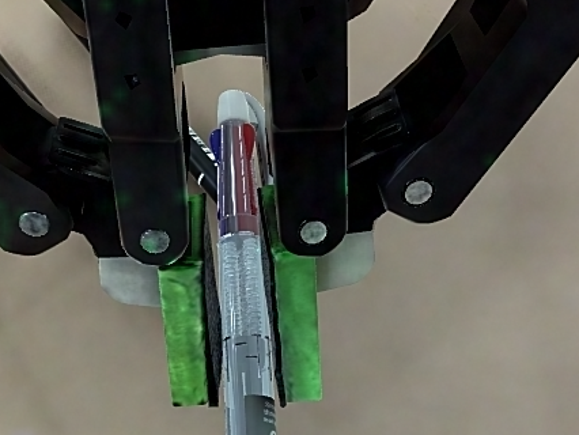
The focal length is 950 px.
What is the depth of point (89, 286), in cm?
32.1
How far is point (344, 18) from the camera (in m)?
0.136
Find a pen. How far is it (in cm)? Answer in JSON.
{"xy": [229, 143], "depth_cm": 21.7}
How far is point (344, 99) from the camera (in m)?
0.144
